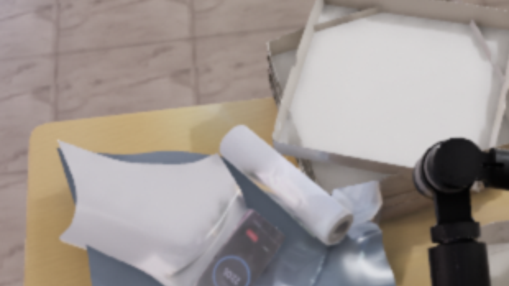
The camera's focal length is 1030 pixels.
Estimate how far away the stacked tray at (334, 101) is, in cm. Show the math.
Real span ≈ 35.6 cm
Edge pixels: (295, 64), (505, 103)
Span in pixels = √((505 - 295)² + (103 - 64)²) = 214 px
Distance from the camera = focal length · real span / span in pixels = 1030 · 35.6 / 214 = 171.3 cm
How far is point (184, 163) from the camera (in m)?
1.76
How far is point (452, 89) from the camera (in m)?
1.73
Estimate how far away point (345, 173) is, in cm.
172.3
